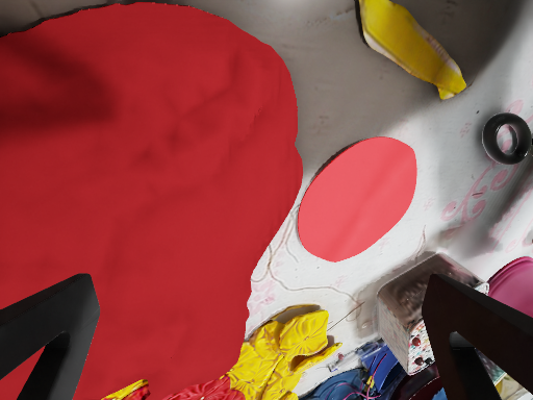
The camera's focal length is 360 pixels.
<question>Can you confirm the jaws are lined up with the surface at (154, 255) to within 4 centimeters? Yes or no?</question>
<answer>No.</answer>
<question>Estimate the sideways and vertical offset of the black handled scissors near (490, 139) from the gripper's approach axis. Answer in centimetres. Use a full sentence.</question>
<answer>To center the black handled scissors near (490, 139) on the tool axis, the gripper moves 16.4 centimeters to the right and 1.6 centimeters down.</answer>
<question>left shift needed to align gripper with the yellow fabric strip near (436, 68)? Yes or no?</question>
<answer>No.</answer>
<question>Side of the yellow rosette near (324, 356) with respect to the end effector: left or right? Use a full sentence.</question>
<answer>Aligning the TCP with the yellow rosette near (324, 356) requires a shift to the right.</answer>
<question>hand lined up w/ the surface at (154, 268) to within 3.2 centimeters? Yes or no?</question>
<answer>No.</answer>
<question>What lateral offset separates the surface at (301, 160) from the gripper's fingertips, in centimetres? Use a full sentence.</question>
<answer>The side offset from the fingertips to the surface at (301, 160) works out to 2.2 centimeters to the right.</answer>
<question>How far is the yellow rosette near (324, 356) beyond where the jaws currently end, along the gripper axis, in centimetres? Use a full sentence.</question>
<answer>The axial distance from the jaws to the yellow rosette near (324, 356) is 13.6 centimeters.</answer>
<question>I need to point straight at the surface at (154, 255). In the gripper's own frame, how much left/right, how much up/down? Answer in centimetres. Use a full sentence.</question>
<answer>To line the gripper up with the surface at (154, 255) in its own frame, it should move 5.5 centimeters to the left and 4.3 centimeters down.</answer>
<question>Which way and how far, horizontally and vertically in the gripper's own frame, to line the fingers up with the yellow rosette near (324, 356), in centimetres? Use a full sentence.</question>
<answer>To center the yellow rosette near (324, 356) on the tool axis, the gripper moves 5.1 centimeters to the right and 19.7 centimeters down.</answer>
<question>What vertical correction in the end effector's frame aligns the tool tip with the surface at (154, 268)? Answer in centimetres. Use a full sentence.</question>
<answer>The TCP, moving up or down in the gripper frame to center on the surface at (154, 268), needs to go 5.0 centimeters down.</answer>
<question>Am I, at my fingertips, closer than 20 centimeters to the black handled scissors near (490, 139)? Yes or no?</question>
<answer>No.</answer>
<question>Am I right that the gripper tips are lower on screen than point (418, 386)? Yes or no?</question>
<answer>No.</answer>
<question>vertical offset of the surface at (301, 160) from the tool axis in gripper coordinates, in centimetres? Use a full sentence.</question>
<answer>The up/down offset of the surface at (301, 160) from the tool axis, in the gripper frame, is 1.0 centimeters down.</answer>
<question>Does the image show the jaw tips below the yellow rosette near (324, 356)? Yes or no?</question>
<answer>No.</answer>
